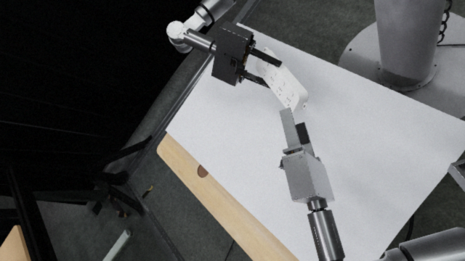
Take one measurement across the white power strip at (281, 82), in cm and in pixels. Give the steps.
Actual size ~ 7.6 cm
Endpoints: (272, 91), (293, 74)
Apparent size = sqrt((293 - 272)**2 + (91 - 74)**2) = 27 px
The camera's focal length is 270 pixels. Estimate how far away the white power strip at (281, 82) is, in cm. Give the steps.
Distance from the camera = focal length * actual size / apparent size = 270 * 7.6 / 27 = 76.0 cm
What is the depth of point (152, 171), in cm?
196.3
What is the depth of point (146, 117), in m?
2.158
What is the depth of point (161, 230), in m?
1.753
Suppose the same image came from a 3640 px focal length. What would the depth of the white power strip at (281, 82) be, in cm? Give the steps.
Distance from the camera = focal length * actual size / apparent size = 3640 * 7.6 / 27 = 1024.6 cm
